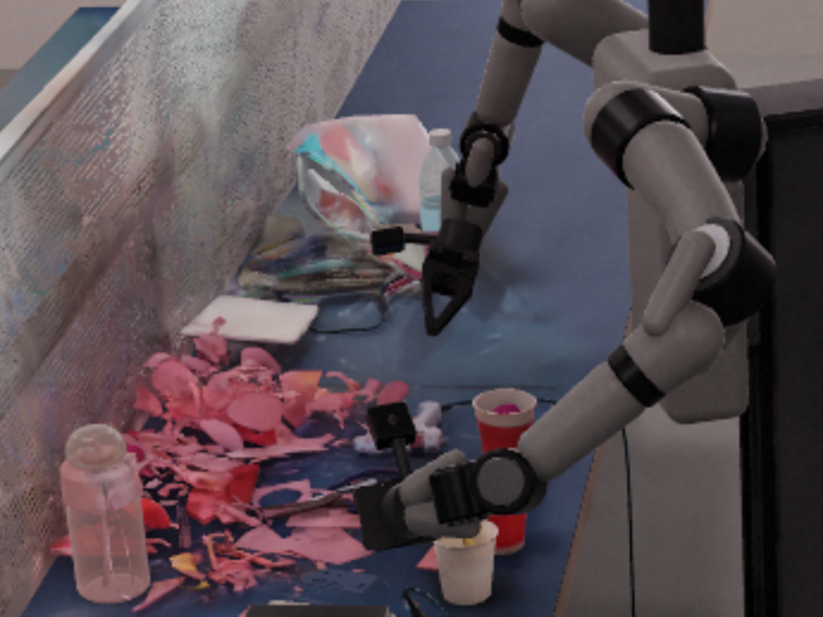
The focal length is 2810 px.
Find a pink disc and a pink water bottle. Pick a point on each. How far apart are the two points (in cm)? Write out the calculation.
Pink disc: pixel (251, 408), depth ~ 350.9 cm
Pink water bottle: pixel (91, 537), depth ~ 313.1 cm
Difference in the image plane ~ 22.2 cm
Depth difference = 350.9 - 313.1 = 37.8 cm
Total distance = sqrt(difference in the image plane**2 + depth difference**2) = sqrt(22.2**2 + 37.8**2) = 43.8 cm
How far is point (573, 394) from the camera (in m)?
2.663
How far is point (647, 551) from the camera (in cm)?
476.0
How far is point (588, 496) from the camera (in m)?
3.333
